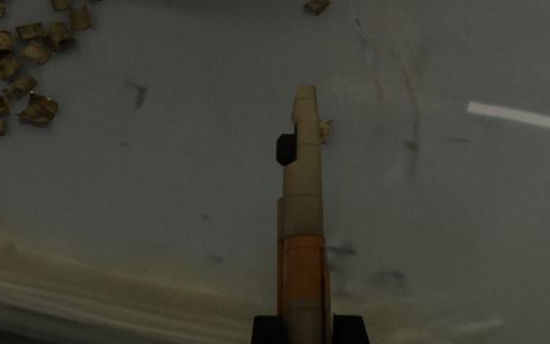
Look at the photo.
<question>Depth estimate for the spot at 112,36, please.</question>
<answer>About 32.4 centimetres from the camera.</answer>
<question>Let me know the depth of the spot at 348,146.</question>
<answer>29.3 centimetres, roughly.</answer>
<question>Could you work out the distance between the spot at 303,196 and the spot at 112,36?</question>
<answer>Just about 19.5 centimetres.</answer>
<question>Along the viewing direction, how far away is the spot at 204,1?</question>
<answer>Close to 34.4 centimetres.</answer>
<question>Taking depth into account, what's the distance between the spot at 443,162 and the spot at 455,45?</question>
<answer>Straight line: 8.8 centimetres.</answer>
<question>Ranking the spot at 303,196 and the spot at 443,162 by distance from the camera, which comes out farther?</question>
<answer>I think the spot at 443,162.</answer>
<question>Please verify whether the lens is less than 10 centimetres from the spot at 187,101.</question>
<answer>No.</answer>
